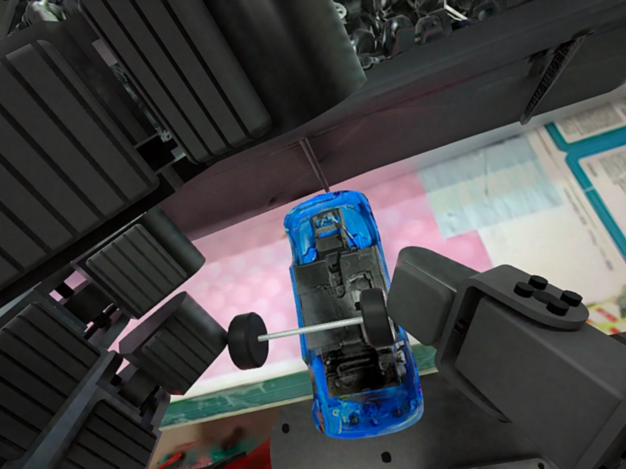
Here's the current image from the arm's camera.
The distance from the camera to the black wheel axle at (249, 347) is 11.5 cm.
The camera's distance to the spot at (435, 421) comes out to 44.2 cm.
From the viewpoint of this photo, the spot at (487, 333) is 8.3 cm away.
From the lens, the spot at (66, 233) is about 4.3 cm away.
